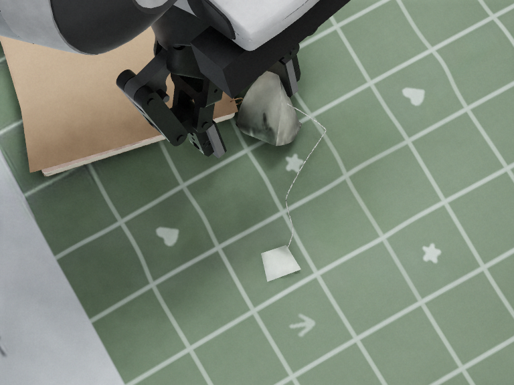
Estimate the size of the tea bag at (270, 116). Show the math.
Actual size ≈ 3.8 cm
Opposite edges: (261, 140), (283, 85)
Size in pixels = √((283 - 261)² + (140 - 85)²) = 59 px
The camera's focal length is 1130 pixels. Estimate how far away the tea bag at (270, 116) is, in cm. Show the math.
Depth = focal length · actual size / size in pixels = 1130 · 3.8 / 59 = 72.8 cm
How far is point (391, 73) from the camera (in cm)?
76.1
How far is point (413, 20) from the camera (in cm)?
77.0
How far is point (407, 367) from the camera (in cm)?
71.2
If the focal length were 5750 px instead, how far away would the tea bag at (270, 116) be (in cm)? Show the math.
Depth = focal length · actual size / size in pixels = 5750 · 3.8 / 59 = 370.3 cm
